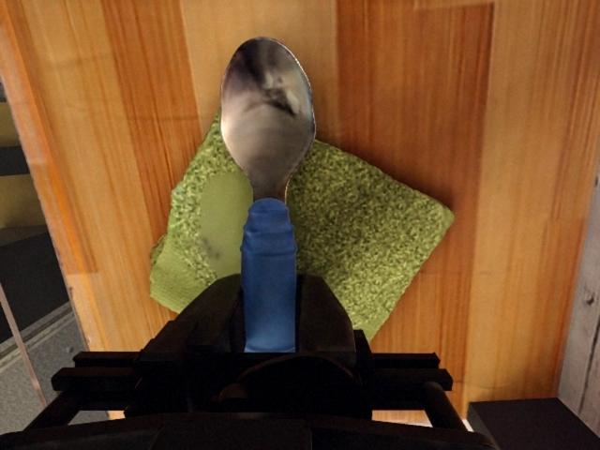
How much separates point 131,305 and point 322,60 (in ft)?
0.480

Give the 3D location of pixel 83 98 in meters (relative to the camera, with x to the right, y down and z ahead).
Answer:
(-0.091, -0.053, 0.116)

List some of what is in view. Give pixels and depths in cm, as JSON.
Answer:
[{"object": "spoon", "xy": [261, 85], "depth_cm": 9.2}]

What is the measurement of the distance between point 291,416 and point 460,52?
0.448 ft

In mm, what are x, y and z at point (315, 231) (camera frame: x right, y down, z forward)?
(7, 3, 120)

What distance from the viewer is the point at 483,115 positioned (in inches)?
4.55

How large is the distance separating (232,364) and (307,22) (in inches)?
4.86

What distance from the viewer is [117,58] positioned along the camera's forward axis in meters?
0.112

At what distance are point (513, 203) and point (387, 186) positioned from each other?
61 mm

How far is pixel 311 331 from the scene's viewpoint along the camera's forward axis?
0.069 m

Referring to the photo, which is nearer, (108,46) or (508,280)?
(108,46)

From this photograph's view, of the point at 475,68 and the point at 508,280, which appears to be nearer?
the point at 475,68

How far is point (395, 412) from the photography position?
15.5 cm

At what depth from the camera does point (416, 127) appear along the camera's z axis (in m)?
0.117

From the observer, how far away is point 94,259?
0.441 feet

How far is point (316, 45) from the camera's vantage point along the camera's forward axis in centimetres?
11.0

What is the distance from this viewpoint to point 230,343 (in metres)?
0.082

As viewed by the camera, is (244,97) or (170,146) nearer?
(244,97)
